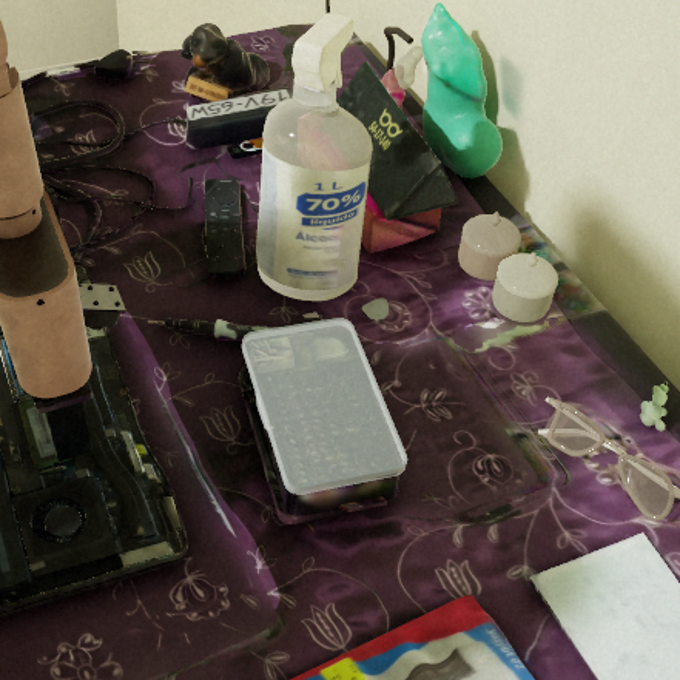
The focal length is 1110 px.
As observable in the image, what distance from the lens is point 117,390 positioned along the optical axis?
0.889 meters

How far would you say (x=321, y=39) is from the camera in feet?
2.717

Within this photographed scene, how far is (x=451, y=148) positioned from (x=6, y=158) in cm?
57.2

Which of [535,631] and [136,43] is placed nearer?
[535,631]

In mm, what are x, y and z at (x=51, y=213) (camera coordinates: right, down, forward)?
(-185, -81, 702)

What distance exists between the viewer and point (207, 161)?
112.7 centimetres

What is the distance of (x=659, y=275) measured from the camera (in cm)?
97.8

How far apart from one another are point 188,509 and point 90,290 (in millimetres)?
183

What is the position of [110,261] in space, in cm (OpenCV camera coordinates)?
(-21.2, -7.2, 101.3)

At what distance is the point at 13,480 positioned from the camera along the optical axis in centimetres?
81.6

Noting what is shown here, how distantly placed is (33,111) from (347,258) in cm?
39.5

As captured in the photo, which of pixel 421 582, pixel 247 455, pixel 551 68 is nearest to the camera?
pixel 421 582

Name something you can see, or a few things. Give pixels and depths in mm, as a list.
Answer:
- spray bottle (313, 256): 956 mm
- tool box (341, 414): 845 mm

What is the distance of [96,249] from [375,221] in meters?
0.260

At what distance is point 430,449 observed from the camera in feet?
2.929

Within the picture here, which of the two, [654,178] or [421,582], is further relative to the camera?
[654,178]

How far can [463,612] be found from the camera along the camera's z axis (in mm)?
782

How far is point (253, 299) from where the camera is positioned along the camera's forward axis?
3.263 feet
